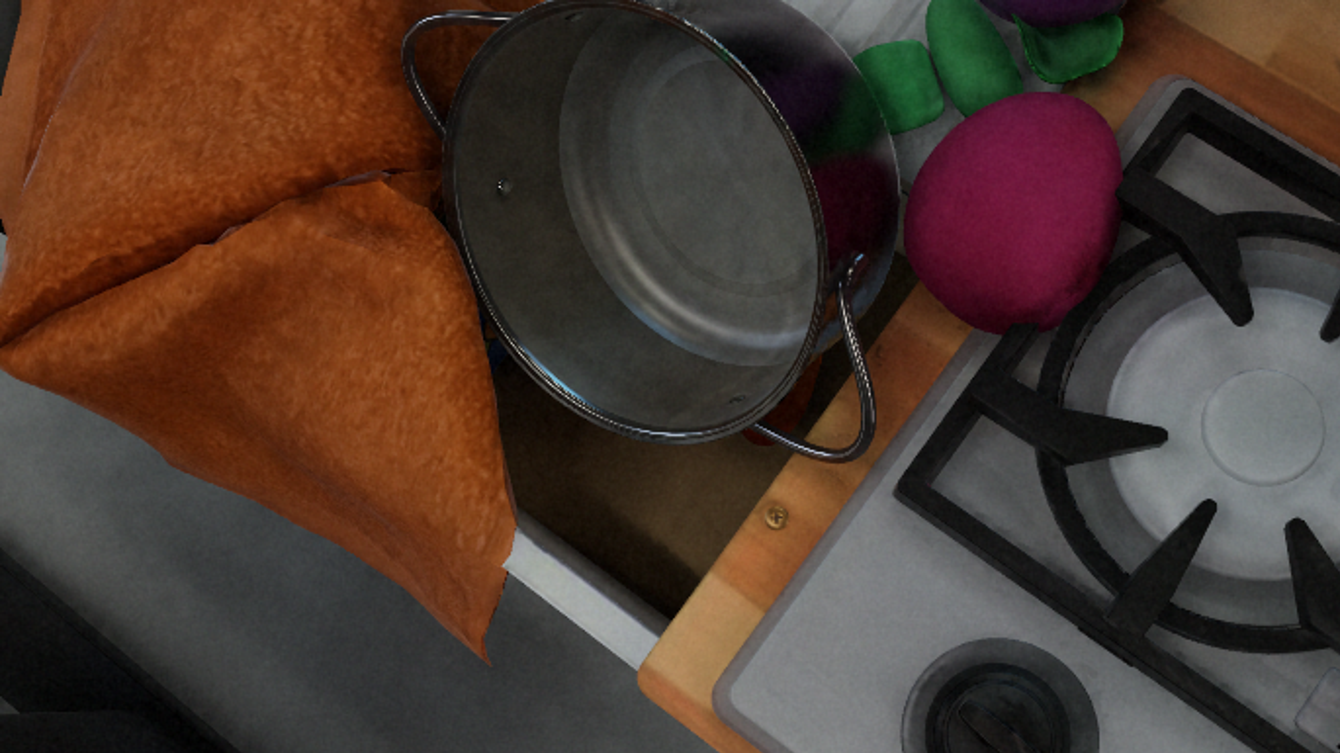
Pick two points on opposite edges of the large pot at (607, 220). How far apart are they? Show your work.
True size ~ 13.5 cm
Opposite edges: (449, 231), (897, 231)
Size in the image = 897 - 449 = 448 px
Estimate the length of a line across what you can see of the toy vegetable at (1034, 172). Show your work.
True size ~ 5.3 cm
Opposite edges: (925, 161), (1120, 182)
Size in the image = sqrt((1120 - 925)**2 + (182 - 161)**2) = 196 px
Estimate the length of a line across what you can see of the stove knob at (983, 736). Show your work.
True size ~ 3.7 cm
Opposite edges: (925, 736), (1071, 736)
Size in the image = 1071 - 925 = 146 px
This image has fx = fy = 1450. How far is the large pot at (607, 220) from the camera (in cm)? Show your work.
Depth = focal length * true size / size in the image = 1450 * 13.5 / 448 = 43.7 cm
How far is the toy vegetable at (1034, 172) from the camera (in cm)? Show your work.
Depth = focal length * true size / size in the image = 1450 * 5.3 / 196 = 39.2 cm
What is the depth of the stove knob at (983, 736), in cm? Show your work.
Depth = focal length * true size / size in the image = 1450 * 3.7 / 146 = 36.7 cm
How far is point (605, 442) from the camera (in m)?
0.510
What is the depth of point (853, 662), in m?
0.386
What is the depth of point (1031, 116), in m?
0.385
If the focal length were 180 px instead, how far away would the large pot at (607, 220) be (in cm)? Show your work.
Depth = focal length * true size / size in the image = 180 * 13.5 / 448 = 5.4 cm
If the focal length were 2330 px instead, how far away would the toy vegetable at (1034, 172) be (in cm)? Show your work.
Depth = focal length * true size / size in the image = 2330 * 5.3 / 196 = 63.0 cm
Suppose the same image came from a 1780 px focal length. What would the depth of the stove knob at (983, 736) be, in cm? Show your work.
Depth = focal length * true size / size in the image = 1780 * 3.7 / 146 = 45.1 cm
